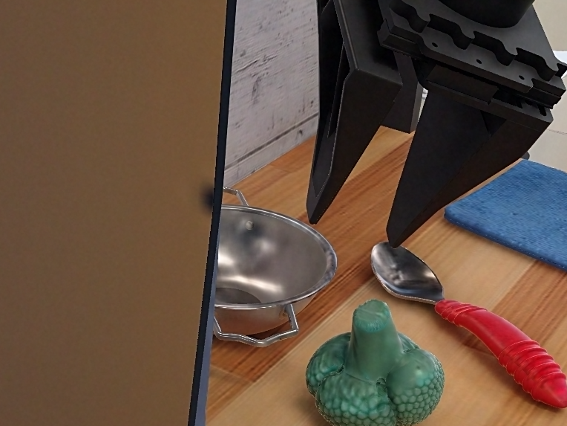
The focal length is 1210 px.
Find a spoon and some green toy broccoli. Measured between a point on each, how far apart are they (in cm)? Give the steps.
Spoon: at (407, 266), depth: about 59.7 cm
Green toy broccoli: at (404, 389), depth: about 45.9 cm
Offset across the image: about 5.2 cm
Depth offset = 59.7 - 45.9 = 13.8 cm
Distance = sqrt(offset across the image^2 + depth offset^2) = sqrt(5.2^2 + 13.8^2) = 14.7 cm
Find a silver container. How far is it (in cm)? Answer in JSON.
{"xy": [288, 273], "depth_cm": 57.3}
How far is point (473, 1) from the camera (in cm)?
45.6
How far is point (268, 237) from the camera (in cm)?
58.2
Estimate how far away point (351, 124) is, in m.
0.464
